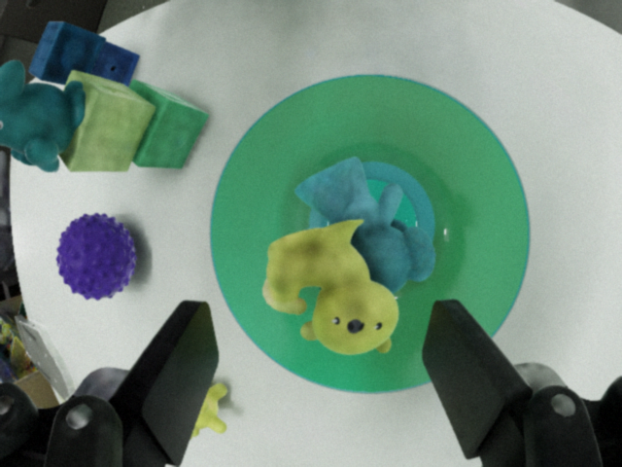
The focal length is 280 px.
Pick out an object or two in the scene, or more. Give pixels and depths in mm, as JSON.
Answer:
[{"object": "teal toy", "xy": [39, 121], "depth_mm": 92}, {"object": "light green block", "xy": [117, 131], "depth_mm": 146}, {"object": "yellow toy", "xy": [313, 260], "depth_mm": 139}, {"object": "dark blue block", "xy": [52, 53], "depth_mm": 129}, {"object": "purple ball", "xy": [86, 264], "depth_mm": 185}]

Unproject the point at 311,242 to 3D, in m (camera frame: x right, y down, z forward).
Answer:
(0.000, 0.005, 0.140)

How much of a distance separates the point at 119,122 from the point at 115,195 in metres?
0.147

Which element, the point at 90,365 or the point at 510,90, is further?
the point at 90,365

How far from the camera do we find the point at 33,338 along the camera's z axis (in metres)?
0.377

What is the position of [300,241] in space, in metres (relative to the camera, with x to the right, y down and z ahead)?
(-0.005, 0.004, 0.137)

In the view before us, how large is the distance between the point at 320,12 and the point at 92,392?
25.6 centimetres

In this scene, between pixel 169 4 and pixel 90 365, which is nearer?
pixel 169 4

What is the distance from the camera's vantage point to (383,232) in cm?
16.0

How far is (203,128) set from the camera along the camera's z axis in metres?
0.217

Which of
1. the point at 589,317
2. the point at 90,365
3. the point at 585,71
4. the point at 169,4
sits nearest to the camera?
the point at 585,71

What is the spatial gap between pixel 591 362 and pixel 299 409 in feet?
0.993

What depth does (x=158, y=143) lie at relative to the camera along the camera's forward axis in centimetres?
18.1

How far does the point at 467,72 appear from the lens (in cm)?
16.0

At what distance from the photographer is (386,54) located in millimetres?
173

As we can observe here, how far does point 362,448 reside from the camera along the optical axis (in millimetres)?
229

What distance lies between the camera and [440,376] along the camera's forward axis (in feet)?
0.197

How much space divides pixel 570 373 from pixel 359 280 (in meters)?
0.254
